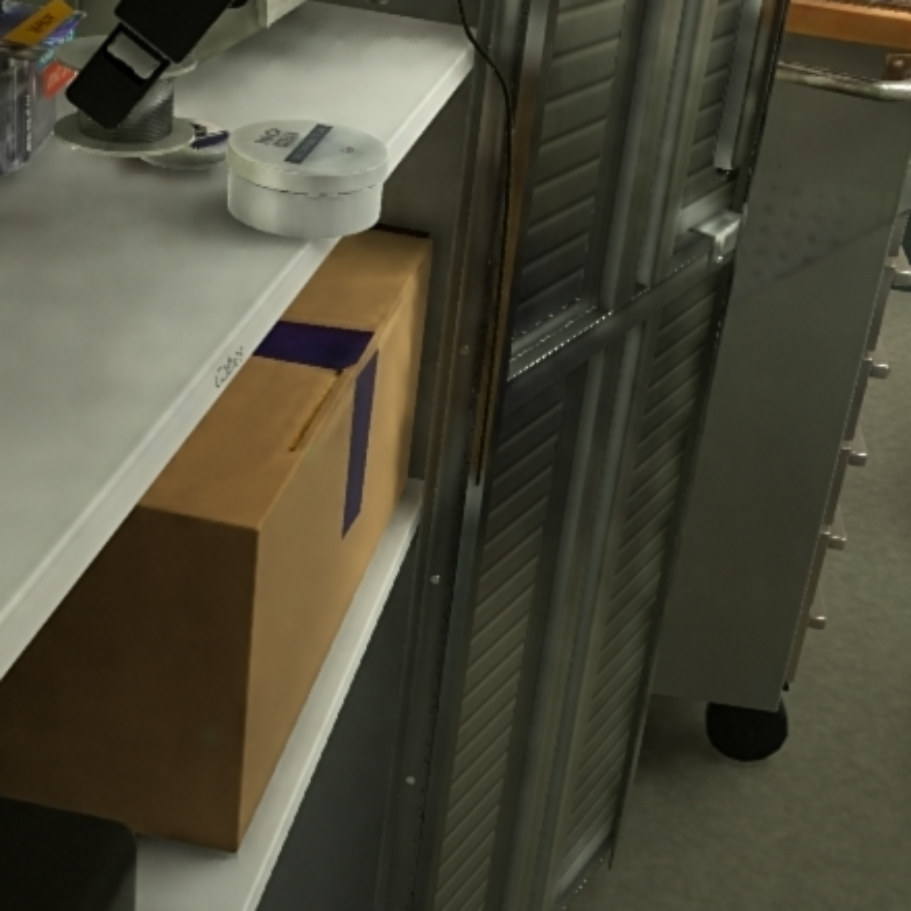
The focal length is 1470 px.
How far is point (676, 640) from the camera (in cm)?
161.7
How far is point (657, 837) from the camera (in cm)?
163.6
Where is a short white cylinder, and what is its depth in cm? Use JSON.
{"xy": [266, 210], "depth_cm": 56.7}
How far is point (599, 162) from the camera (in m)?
1.014
